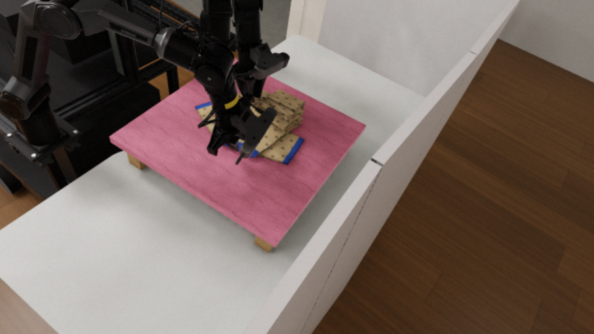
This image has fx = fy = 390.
<question>Is the spot at (338,79) nearer to the point the photo was taken from than the spot at (448,162)? True or false?</question>
<answer>true</answer>
<question>What's the distance from my viewpoint to the spot at (429,212)?</question>
<answer>approximately 1.98 metres</answer>
<question>Can you tell me which is farther away, the spot at (530,224) or the spot at (466,62)?</question>
<answer>the spot at (530,224)</answer>
<question>For the log: distance between the spot at (530,224) and the spot at (122,98)?</question>
<answer>approximately 2.02 metres</answer>
